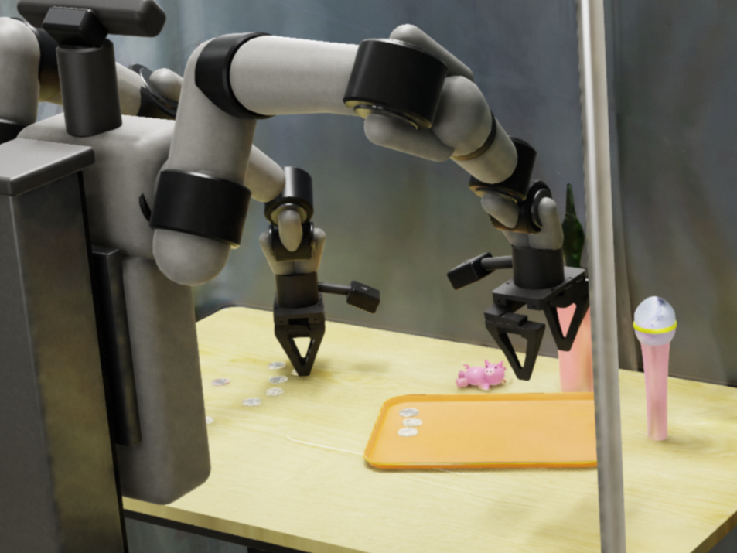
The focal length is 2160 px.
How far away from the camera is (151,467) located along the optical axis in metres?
2.336

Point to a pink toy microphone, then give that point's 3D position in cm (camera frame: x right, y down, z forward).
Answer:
[652,322], at (33.5, 5.4, 255.2)

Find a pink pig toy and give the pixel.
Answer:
(497, 377)

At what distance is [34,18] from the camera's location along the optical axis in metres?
2.291

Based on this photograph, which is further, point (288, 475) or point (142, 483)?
point (288, 475)

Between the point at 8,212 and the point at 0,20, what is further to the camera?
the point at 0,20

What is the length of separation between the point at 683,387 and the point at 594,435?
7.50 inches

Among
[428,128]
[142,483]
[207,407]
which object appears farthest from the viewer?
[207,407]

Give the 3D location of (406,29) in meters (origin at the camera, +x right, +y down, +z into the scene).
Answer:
(0.036, -0.234, 2.044)

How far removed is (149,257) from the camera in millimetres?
2269

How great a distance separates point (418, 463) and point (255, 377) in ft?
1.355

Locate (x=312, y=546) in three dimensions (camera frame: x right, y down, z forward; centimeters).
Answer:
(-6.3, 30.4, 243.2)

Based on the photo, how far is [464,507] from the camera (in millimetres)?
2477

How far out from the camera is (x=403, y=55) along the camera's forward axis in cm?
201.0

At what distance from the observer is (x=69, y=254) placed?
2211 millimetres

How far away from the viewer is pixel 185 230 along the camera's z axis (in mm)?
2176

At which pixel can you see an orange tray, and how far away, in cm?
[472,425], 269.8 cm

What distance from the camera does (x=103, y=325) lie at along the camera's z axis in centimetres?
228.4

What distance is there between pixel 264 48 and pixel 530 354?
47.9 cm

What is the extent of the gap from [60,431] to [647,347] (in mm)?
738
